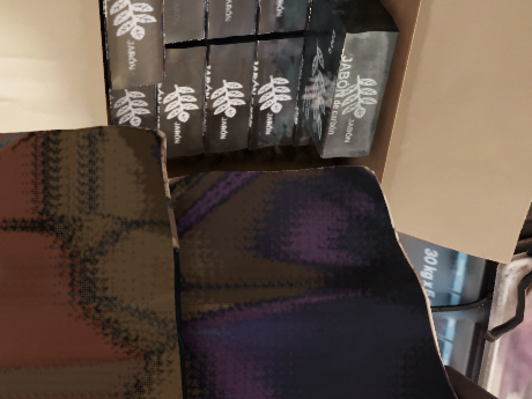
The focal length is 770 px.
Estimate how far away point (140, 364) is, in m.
0.083
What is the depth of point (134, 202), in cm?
10.4
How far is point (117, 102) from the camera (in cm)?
55.3
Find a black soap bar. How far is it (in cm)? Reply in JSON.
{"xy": [273, 74], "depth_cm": 55.8}
